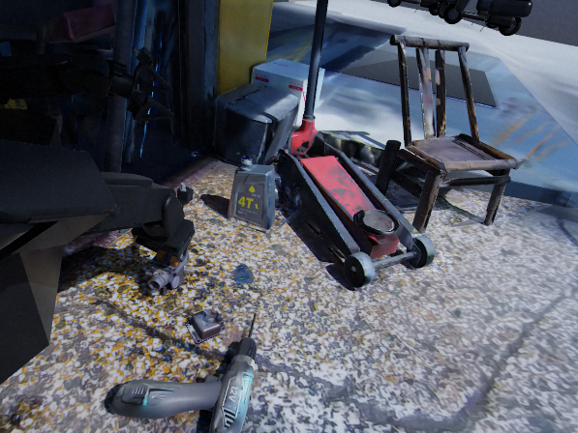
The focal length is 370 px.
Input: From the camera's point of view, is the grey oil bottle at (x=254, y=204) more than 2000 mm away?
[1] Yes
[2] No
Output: [2]
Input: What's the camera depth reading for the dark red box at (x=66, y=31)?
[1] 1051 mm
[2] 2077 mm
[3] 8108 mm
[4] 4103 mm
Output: [1]
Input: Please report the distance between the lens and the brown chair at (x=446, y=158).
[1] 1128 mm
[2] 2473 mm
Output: [1]
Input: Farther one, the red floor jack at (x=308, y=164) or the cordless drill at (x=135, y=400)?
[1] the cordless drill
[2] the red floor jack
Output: [2]
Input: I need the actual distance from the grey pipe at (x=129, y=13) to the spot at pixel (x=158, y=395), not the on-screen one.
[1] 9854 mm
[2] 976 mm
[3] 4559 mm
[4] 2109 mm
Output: [2]
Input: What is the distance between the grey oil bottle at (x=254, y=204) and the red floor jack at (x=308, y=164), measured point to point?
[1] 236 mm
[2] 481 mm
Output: [1]
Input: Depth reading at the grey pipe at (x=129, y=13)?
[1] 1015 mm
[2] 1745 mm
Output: [1]
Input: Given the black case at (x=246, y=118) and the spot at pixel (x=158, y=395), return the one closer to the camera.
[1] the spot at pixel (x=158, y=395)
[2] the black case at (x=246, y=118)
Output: [1]
